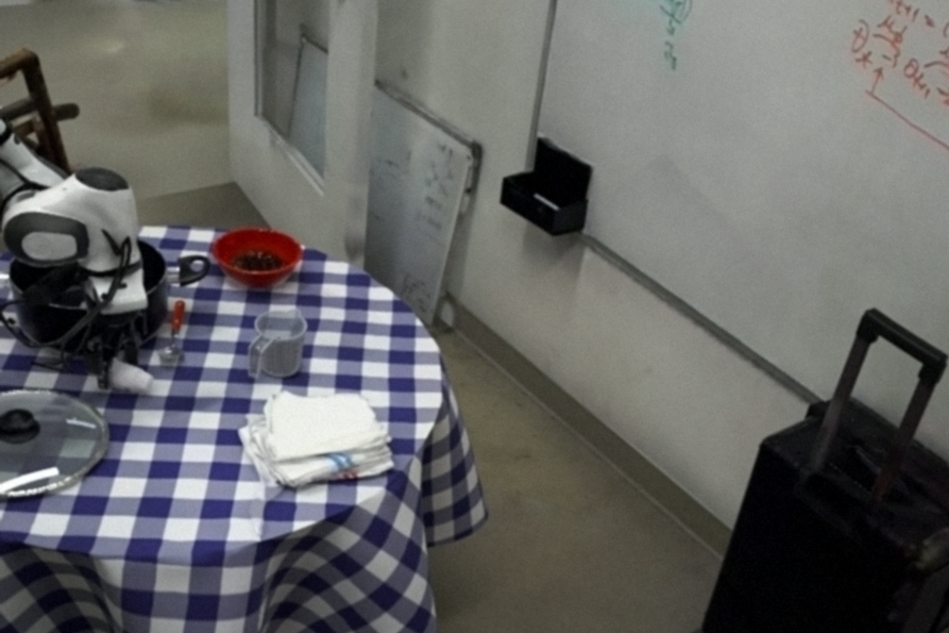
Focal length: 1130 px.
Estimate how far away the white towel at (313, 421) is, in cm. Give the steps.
True size ≈ 17.7 cm
Edge pixels: (265, 430), (373, 412)
Size in the image = √((373 − 265)² + (430 − 412)²) = 109 px
Distance from the camera = focal length × true size ÷ size in the image = 1130 × 17.7 ÷ 109 = 183.5 cm
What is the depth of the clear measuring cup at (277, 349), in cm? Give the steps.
True size ≈ 11.2 cm
Edge pixels: (277, 310), (277, 377)
Size in the image = 377 − 310 = 67 px
Distance from the camera = focal length × true size ÷ size in the image = 1130 × 11.2 ÷ 67 = 188.9 cm
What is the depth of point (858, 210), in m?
2.169
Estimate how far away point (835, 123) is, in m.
2.150
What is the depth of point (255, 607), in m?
1.631
